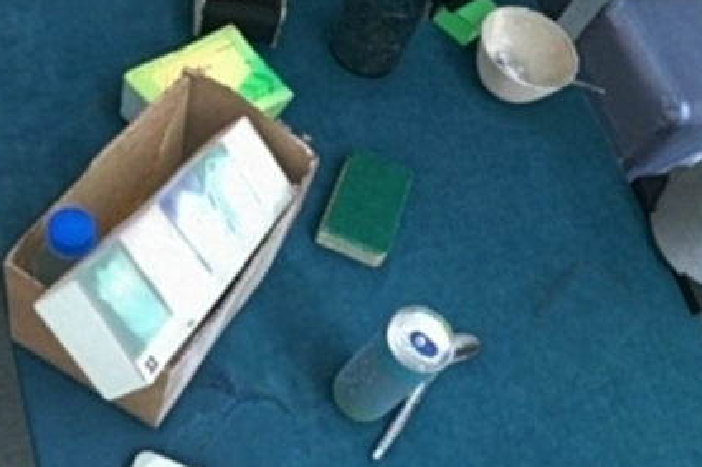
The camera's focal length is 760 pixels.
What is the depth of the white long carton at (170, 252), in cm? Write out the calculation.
True size: about 7.8 cm
Edges: (133, 212), (215, 300)
Size in pixels = sqrt((215 - 133)^2 + (300 - 212)^2) = 120 px
Depth = focal length * true size / size in pixels = 760 * 7.8 / 120 = 49.4 cm
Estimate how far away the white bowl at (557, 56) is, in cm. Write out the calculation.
True size: about 11.8 cm
Edges: (477, 54), (576, 54)
Size in pixels = 576 - 477 = 99 px
Depth = focal length * true size / size in pixels = 760 * 11.8 / 99 = 90.6 cm
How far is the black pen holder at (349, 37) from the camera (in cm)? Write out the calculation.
True size: about 8.3 cm
Edges: (342, 3), (416, 29)
Size in pixels = sqrt((416 - 342)^2 + (29 - 3)^2) = 78 px
Depth = focal length * true size / size in pixels = 760 * 8.3 / 78 = 80.9 cm
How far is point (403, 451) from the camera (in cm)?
68.2
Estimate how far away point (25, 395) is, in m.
0.62
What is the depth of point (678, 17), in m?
0.98
